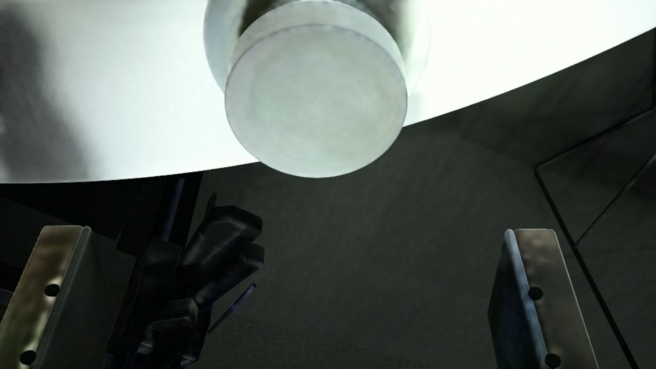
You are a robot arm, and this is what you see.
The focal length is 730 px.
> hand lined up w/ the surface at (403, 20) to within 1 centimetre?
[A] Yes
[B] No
[B]
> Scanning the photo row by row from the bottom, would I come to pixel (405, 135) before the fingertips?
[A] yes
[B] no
[B]
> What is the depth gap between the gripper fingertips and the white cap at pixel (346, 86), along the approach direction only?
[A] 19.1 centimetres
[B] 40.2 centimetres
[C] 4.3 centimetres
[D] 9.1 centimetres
[C]
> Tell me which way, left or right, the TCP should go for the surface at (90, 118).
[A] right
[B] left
[B]
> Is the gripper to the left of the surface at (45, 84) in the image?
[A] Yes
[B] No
[B]
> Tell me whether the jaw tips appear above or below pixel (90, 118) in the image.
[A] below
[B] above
[A]
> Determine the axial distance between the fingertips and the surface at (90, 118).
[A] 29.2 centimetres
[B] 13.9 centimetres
[B]
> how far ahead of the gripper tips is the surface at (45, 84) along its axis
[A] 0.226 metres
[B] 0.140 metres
[B]
